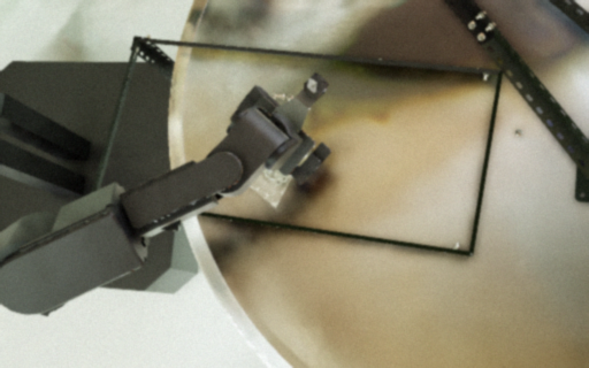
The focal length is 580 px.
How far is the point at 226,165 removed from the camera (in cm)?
69.2

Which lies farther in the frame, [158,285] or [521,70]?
[158,285]

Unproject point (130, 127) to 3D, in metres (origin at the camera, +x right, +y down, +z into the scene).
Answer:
(-0.433, -0.150, 1.522)

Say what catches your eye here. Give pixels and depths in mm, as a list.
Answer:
- black bracket (583, 185): 841 mm

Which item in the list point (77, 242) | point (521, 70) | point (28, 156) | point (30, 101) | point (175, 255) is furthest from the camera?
point (30, 101)

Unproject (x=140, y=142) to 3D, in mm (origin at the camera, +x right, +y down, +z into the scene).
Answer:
(-402, -110, 1508)

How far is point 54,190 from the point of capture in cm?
145.7

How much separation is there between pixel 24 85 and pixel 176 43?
83.6 centimetres

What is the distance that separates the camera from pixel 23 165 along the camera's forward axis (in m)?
1.259

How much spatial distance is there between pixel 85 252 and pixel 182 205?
0.399 ft

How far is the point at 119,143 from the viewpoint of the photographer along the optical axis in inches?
59.74

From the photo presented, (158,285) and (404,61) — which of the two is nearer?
(404,61)

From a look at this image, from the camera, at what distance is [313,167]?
0.830m

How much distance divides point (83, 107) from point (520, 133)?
1.150 metres

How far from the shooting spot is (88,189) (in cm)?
150.3

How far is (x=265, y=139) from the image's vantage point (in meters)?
0.707

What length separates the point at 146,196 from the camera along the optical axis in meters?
0.689

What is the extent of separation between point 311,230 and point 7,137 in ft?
3.586
